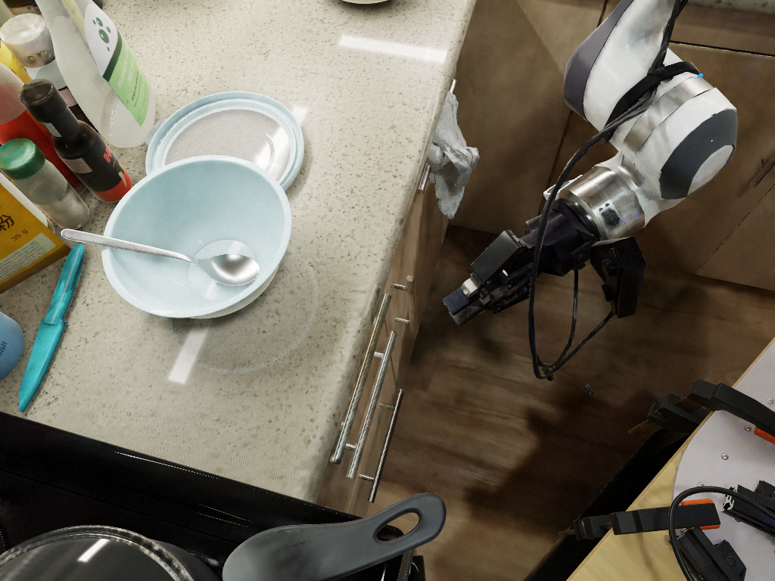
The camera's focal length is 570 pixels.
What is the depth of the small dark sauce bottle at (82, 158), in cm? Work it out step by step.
Real span ≈ 4.6 cm
Endpoints: (70, 169), (103, 141)
Apparent span = √((103 − 70)² + (169 − 141)²) = 43 px
Depth = focal length × real span / apparent span = 570 × 4.6 / 43 = 61.0 cm
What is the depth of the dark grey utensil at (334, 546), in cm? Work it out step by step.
Real span ≈ 14.4 cm
Endpoints: (222, 573), (444, 520)
Apparent span = √((444 − 222)² + (573 − 520)²) = 228 px
Depth = focal length × real span / apparent span = 570 × 14.4 / 228 = 36.0 cm
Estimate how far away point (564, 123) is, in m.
1.11
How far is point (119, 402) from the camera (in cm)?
56.7
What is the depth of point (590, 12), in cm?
89.4
